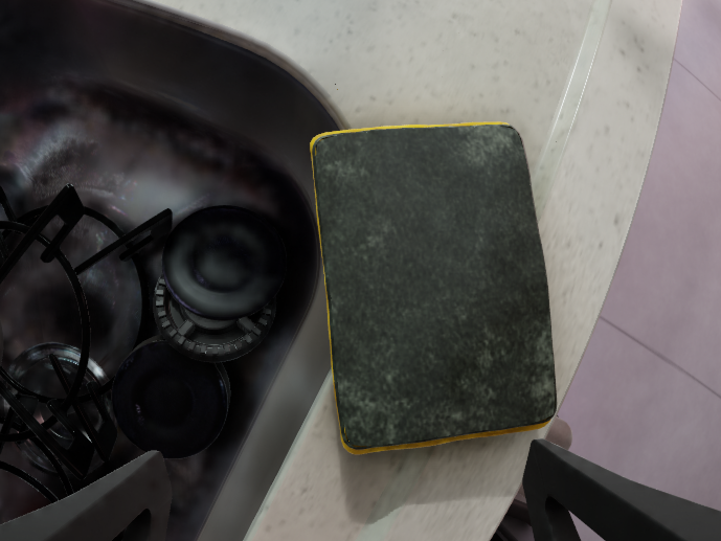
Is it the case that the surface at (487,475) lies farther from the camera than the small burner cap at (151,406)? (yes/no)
no
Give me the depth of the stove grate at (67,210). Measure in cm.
approx. 22.9 centimeters
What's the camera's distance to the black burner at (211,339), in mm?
approx. 277 millimeters
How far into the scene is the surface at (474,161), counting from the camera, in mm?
approx. 171 millimeters
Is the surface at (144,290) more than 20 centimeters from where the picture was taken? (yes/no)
yes
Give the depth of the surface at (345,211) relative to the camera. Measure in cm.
approx. 16.6 centimeters
